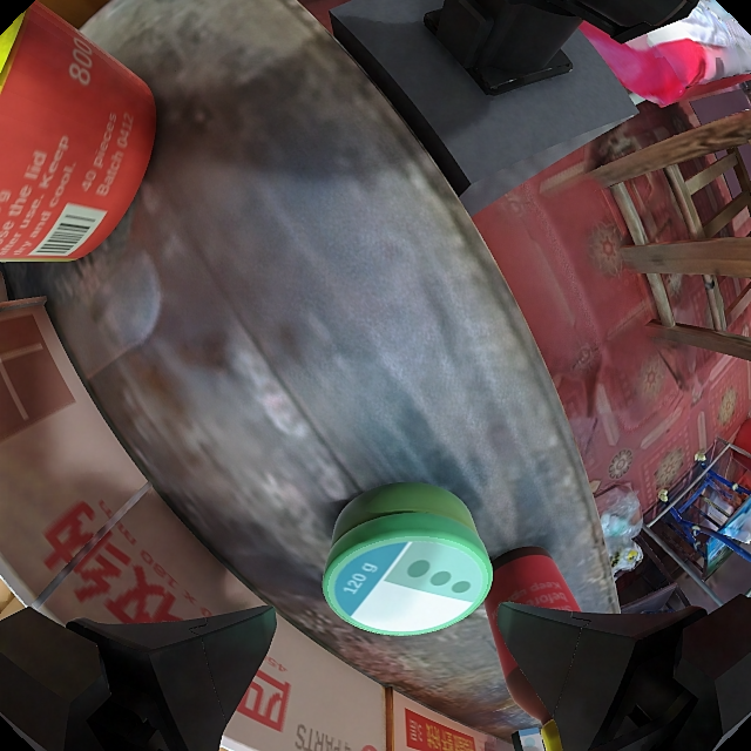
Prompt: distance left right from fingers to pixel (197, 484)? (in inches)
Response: Left: 4.6 inches

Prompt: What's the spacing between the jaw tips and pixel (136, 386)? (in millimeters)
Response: About 185 millimeters

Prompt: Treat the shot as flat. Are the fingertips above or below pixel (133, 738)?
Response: Above

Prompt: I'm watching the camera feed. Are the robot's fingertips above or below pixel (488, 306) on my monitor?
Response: Below

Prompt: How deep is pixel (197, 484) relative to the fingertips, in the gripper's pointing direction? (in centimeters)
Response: About 8.1 centimeters

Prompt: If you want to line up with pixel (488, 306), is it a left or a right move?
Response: Right

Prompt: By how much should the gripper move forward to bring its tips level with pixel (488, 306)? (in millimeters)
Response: About 40 millimeters

